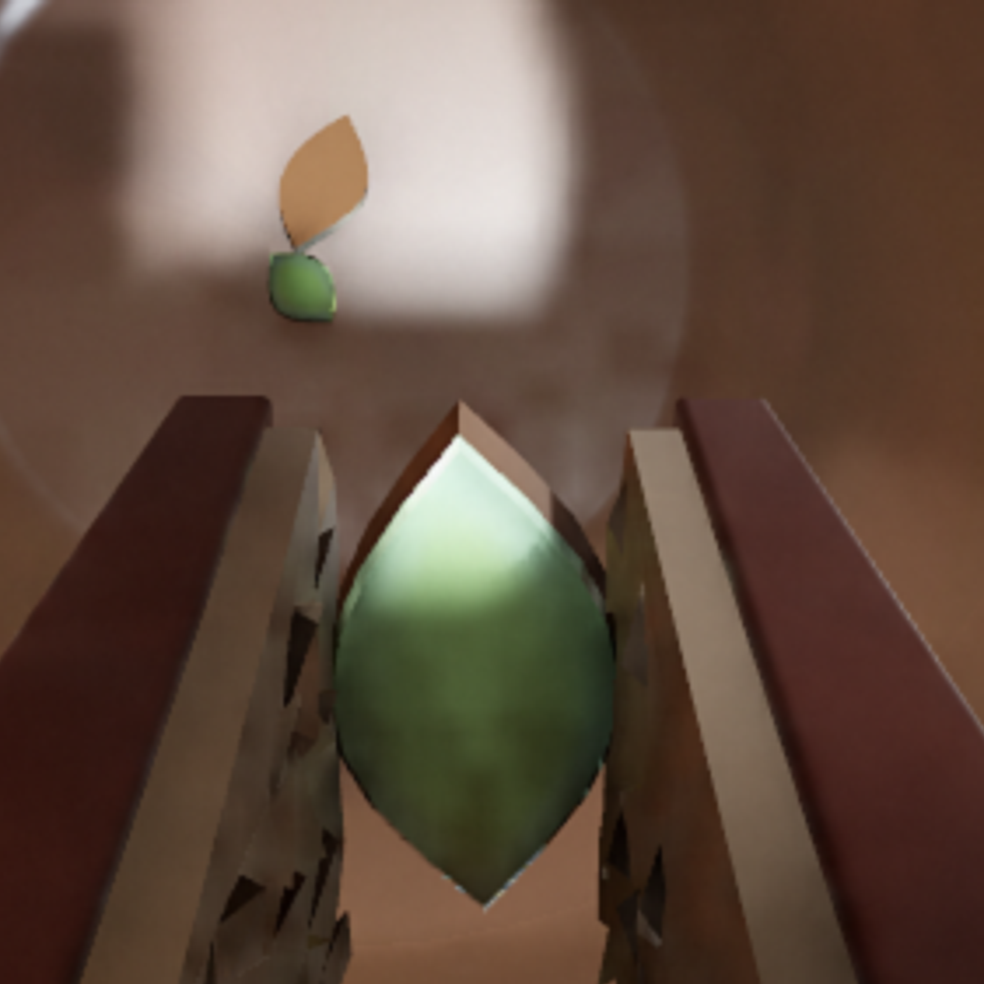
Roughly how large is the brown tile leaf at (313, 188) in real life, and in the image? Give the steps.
Real size: about 1.4 cm
Opposite edges: (280, 210), (364, 157)
Apparent size = sqrt((364 - 280)^2 + (210 - 157)^2) = 99 px
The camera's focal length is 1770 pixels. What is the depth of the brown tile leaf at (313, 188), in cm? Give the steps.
Depth = focal length * real size / apparent size = 1770 * 1.4 / 99 = 25.0 cm
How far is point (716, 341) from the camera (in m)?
0.271
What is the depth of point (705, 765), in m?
0.044
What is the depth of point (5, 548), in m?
0.258
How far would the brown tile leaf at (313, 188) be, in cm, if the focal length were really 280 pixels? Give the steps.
Depth = focal length * real size / apparent size = 280 * 1.4 / 99 = 4.0 cm
